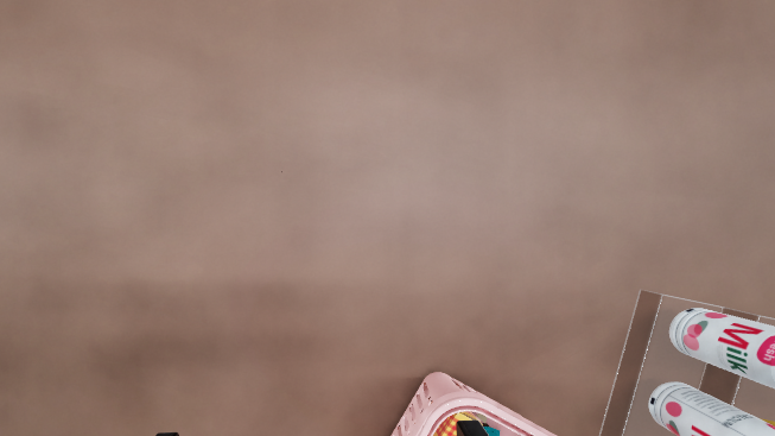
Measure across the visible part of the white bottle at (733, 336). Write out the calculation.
Real size ≈ 6.0 cm
Edge pixels: (722, 369), (740, 317)
Size in the image = sqrt((740 - 722)^2 + (369 - 317)^2) = 55 px
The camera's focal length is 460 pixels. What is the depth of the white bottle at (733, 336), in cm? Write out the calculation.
Depth = focal length * real size / size in the image = 460 * 6.0 / 55 = 50.2 cm
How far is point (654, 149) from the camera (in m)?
0.599
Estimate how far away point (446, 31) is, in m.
0.591
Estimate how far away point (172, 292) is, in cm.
63.1
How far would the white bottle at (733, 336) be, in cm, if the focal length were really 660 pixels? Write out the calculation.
Depth = focal length * real size / size in the image = 660 * 6.0 / 55 = 72.0 cm
